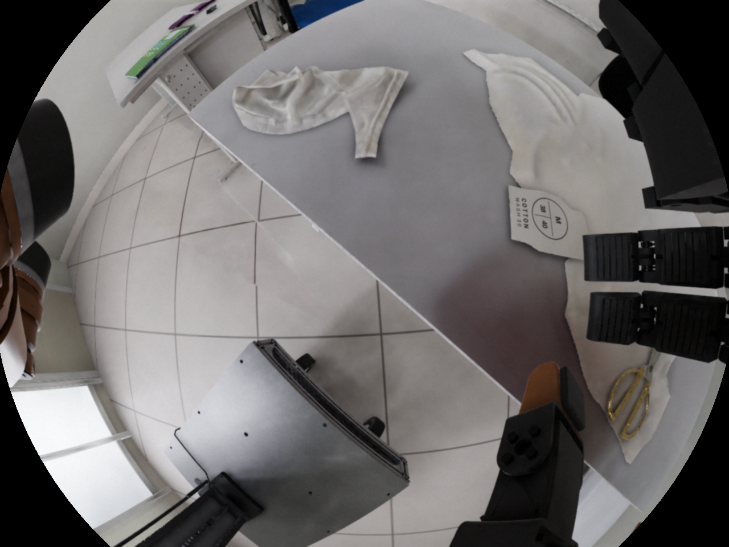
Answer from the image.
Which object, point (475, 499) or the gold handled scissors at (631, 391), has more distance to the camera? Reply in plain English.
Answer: Given point (475, 499) and the gold handled scissors at (631, 391), the farther one from the lens is point (475, 499).
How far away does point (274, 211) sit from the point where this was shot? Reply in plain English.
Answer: The distance from the camera to point (274, 211) comes out to 107.5 centimetres.
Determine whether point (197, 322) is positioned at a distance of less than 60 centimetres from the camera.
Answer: no
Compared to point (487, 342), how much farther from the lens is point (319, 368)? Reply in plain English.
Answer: The distance from the camera to point (319, 368) minus the distance to point (487, 342) comes out to 70.9 centimetres.
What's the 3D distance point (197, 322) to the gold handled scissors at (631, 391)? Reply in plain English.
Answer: A straight line from point (197, 322) to the gold handled scissors at (631, 391) would be 142.0 centimetres long.
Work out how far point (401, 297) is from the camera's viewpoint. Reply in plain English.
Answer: Point (401, 297) sits 24.8 centimetres from the camera.
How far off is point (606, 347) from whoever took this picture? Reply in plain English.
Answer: The estimated depth of point (606, 347) from the camera is 20.9 centimetres.
